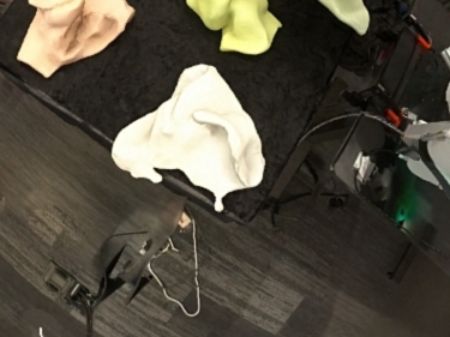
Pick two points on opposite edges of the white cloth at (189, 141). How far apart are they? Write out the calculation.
Actual span ≈ 16.4 cm
Edges: (158, 108), (235, 189)
Span in pixels = √((235 - 158)² + (189 - 108)²) = 112 px
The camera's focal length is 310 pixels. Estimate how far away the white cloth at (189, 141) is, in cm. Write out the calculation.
Depth = focal length × actual span / span in pixels = 310 × 16.4 / 112 = 45.4 cm
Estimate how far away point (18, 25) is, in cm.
45.7
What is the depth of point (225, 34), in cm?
47.9
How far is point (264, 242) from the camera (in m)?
1.365
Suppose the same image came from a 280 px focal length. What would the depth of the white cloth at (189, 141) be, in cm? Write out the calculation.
Depth = focal length × actual span / span in pixels = 280 × 16.4 / 112 = 41.0 cm
